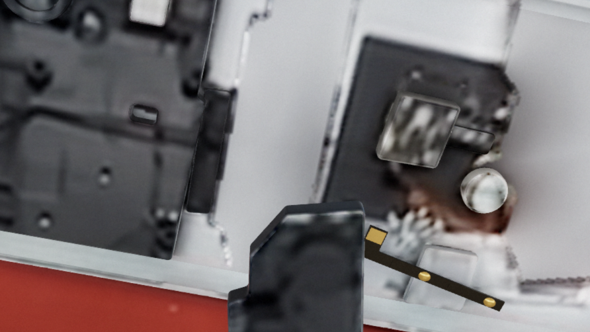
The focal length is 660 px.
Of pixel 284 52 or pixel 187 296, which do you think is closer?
pixel 284 52

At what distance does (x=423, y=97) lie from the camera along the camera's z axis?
0.12 meters

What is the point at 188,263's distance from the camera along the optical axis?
141 mm

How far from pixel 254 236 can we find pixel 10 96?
0.06 meters

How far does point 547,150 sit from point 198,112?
70mm

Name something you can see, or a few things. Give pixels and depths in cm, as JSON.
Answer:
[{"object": "round buzzer motor", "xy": [475, 190], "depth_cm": 13.2}]

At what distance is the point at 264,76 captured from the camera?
0.13m

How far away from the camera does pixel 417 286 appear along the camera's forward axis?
140 millimetres

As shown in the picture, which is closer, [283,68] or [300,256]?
[300,256]

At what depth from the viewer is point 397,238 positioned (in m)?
0.14

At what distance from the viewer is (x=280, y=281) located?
8.9 centimetres

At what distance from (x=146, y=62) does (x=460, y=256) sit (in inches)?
2.94

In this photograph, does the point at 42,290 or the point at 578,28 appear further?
the point at 42,290

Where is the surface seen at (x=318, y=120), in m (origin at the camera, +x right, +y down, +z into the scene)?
(0.005, -0.009, 0.130)

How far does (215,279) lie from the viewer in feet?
0.46

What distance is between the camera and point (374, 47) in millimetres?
125

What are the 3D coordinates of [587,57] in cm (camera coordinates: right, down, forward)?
(5.6, -2.1, 12.6)

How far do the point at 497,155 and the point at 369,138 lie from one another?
0.03m
